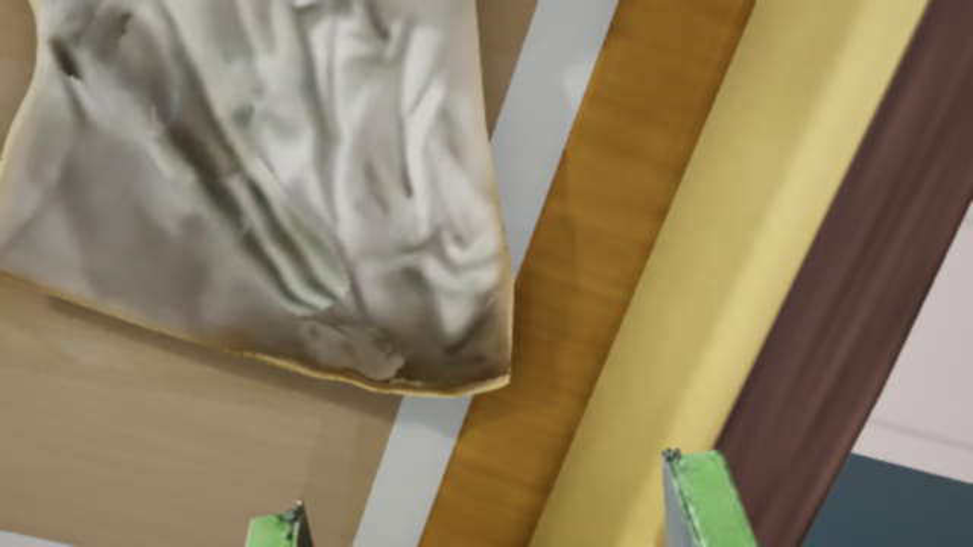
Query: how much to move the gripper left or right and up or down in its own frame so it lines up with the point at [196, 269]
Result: 6.6 cm left, 2.0 cm down.
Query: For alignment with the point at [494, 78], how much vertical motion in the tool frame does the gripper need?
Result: 2.4 cm up.
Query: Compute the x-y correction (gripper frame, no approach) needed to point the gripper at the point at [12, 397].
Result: 12.5 cm left, 6.6 cm down.
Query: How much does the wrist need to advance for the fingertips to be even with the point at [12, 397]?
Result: 15.4 cm.
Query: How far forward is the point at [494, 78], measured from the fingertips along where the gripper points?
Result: 15.3 cm.
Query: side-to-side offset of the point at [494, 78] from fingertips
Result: 1.1 cm right.
